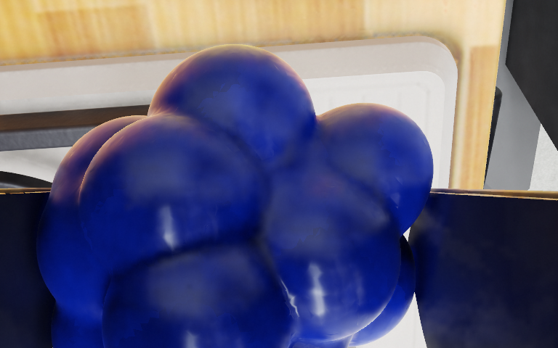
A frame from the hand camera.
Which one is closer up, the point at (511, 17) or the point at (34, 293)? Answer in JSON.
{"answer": "point at (34, 293)"}
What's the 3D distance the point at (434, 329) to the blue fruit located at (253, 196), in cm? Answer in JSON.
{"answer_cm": 2.9}
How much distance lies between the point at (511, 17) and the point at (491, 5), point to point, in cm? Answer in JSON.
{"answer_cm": 48.1}
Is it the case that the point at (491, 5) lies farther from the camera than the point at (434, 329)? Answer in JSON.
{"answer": true}
